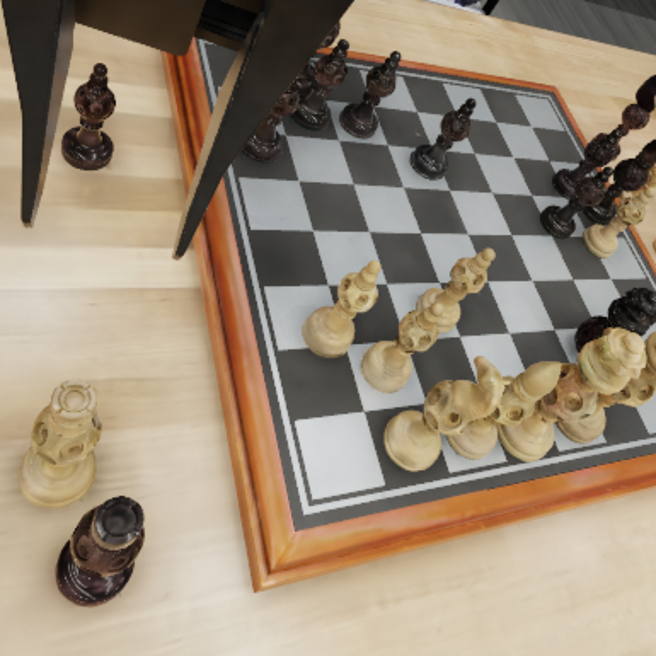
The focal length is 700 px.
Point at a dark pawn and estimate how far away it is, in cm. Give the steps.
Location: (563, 179)
Edge pixels: (557, 191), (620, 133)
Span in the image = √((620 - 557)² + (191 - 133)²) = 86 px
Physical span ≈ 6.8 cm
Distance = focal length × physical span / span in the image = 700 × 6.8 / 86 = 55.3 cm
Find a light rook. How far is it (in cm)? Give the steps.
Location: (62, 423)
Edge pixels: (30, 433), (93, 453)
Span in the image = √((93 - 30)² + (453 - 433)²) = 66 px
Physical span ≈ 2.5 cm
Distance = focal length × physical span / span in the image = 700 × 2.5 / 66 = 26.5 cm
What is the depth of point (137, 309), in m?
0.369
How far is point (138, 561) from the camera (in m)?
0.301
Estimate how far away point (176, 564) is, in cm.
30.7
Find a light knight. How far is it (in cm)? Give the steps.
Location: (416, 428)
Edge pixels: (427, 394), (461, 433)
Span in the image = √((461 - 427)² + (433 - 394)²) = 52 px
Physical span ≈ 2.4 cm
Distance = focal length × physical span / span in the image = 700 × 2.4 / 52 = 32.3 cm
